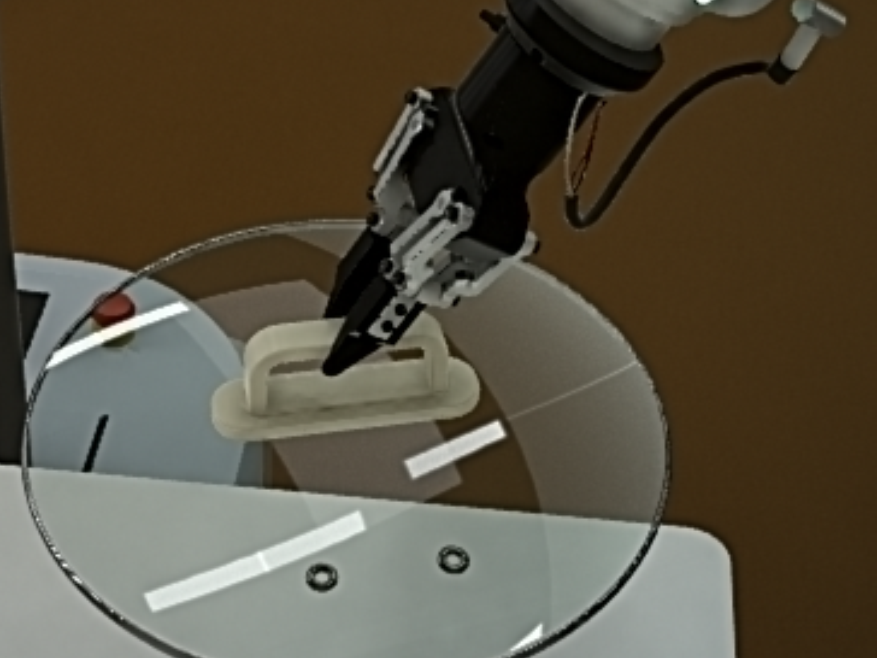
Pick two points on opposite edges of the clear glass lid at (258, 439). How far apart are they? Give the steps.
Physical size: about 28.2 cm
Endpoints: (33, 383), (655, 539)
Apparent size = sqrt((655 - 33)^2 + (539 - 383)^2) = 641 px
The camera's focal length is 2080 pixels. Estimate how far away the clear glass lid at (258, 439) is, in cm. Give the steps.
Depth = focal length * physical size / apparent size = 2080 * 28.2 / 641 = 91.5 cm
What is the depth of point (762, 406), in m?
2.31
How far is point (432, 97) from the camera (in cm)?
88.0
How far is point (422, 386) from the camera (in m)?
0.91
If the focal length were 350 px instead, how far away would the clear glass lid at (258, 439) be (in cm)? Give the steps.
Depth = focal length * physical size / apparent size = 350 * 28.2 / 641 = 15.4 cm
